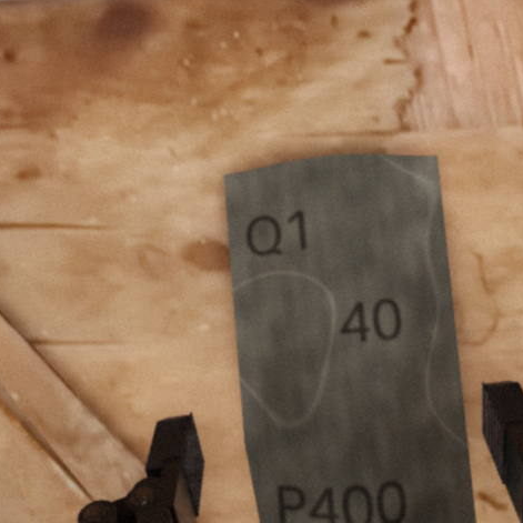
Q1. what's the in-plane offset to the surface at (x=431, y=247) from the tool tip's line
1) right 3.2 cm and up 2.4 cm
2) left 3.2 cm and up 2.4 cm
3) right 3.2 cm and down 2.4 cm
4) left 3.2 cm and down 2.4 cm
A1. 1)

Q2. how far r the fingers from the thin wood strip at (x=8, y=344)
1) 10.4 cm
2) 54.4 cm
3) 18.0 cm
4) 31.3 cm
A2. 1)

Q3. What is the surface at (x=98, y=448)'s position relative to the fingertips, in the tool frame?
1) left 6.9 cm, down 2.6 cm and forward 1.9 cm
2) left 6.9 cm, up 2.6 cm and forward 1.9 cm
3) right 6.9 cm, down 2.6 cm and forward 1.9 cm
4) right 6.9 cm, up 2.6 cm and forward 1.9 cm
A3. 1)

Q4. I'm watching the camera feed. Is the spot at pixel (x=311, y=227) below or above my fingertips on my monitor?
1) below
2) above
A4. 2)

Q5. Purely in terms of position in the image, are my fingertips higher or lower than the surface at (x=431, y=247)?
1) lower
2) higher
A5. 1)

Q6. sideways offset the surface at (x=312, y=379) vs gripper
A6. left 0.6 cm

